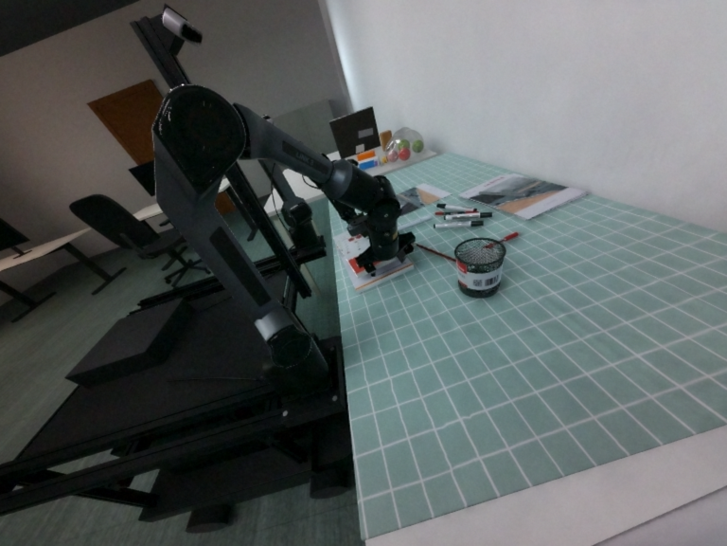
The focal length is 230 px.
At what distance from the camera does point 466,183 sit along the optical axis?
0.940 metres

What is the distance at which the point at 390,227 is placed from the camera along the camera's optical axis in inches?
16.54

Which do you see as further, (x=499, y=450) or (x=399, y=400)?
(x=399, y=400)

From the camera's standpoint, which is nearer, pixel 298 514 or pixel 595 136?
pixel 595 136

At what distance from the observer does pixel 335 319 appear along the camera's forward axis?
5.287 feet

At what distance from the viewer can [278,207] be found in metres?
1.400

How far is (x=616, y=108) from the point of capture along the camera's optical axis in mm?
542

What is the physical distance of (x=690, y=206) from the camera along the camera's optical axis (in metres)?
0.482

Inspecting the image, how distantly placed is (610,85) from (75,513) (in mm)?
2591

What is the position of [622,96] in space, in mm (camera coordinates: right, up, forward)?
(585, 399, 525)

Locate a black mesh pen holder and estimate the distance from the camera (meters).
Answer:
(478, 285), 0.469 meters

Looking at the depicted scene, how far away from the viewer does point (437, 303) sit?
51.2 centimetres

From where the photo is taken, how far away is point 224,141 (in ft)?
0.709

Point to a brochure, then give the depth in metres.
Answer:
[422,191], 0.996 metres

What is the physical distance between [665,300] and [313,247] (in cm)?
89.8

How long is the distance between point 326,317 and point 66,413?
3.800ft

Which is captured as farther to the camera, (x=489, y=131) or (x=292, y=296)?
(x=489, y=131)

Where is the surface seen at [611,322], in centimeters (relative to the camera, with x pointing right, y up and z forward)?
(40.9, -8.2, 38.3)

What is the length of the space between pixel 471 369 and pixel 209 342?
2.401 ft
